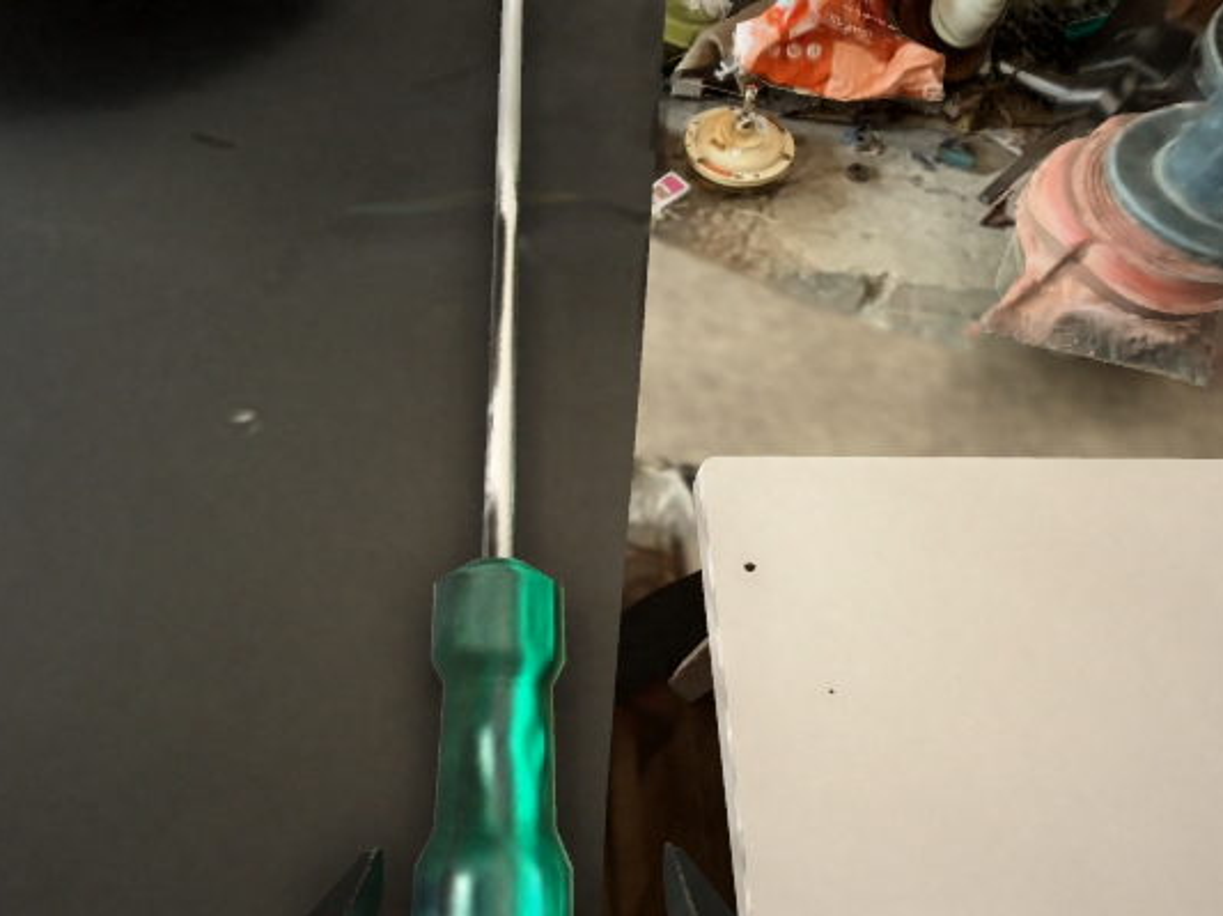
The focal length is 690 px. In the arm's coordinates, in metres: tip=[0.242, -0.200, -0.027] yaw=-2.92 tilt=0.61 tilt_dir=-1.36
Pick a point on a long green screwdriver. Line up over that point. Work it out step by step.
Long green screwdriver: at (519, 627)
Spot straight below the gripper: (525, 856)
Error right in the picture ≈ 0.000 m
Error up in the picture ≈ 0.026 m
Picture right, in the arm's axes = (cos(yaw), sin(yaw)) = (cos(-2.92), sin(-2.92)) = (-0.976, -0.220)
Picture up, in the arm's axes = (-sin(yaw), cos(yaw)) = (0.220, -0.976)
Move = error right * picture right + error up * picture up = 0.000 * (-0.976, -0.220) + 0.026 * (0.220, -0.976) = (0.006, -0.025) m
New position = tip + move = (0.242, -0.200) + (0.006, -0.025) = (0.248, -0.225) m
Length of the move = sqrt(0.006^2 + (-0.025)^2) = 0.026 m
Lined up before the move (within 0.02 m)? 0.026 >= 0.02, so no
